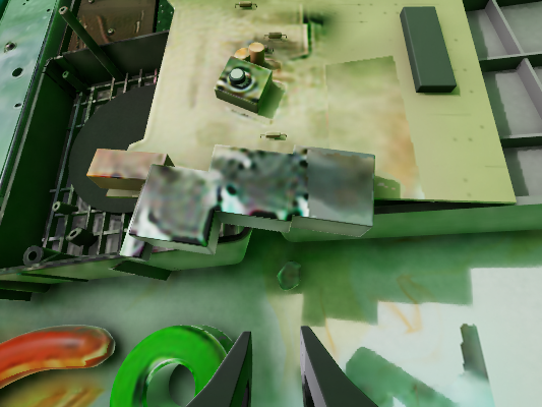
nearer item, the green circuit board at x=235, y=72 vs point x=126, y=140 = the green circuit board at x=235, y=72
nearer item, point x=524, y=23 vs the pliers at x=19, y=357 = the pliers at x=19, y=357
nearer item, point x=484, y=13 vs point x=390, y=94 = point x=390, y=94
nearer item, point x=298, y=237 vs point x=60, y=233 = point x=298, y=237
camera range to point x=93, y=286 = 6.1 inches
